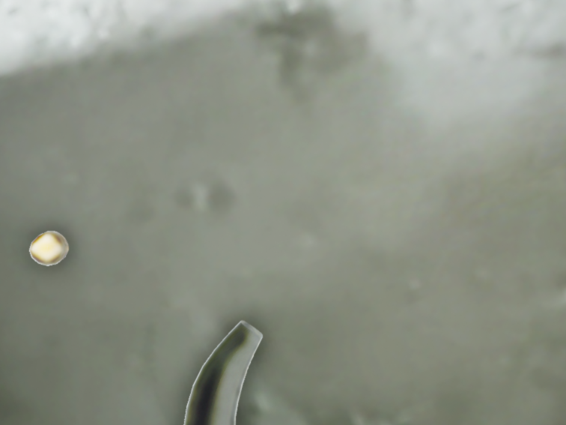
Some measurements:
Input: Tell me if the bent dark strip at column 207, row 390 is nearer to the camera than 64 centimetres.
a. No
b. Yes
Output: b
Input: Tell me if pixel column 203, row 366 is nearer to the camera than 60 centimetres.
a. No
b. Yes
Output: b
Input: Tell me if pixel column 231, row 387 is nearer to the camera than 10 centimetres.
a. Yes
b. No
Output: b
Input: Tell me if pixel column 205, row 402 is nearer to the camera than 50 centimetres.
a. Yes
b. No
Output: a
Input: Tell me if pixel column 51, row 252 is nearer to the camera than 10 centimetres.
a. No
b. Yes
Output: a
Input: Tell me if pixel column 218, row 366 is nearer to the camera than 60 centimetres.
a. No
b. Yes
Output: b
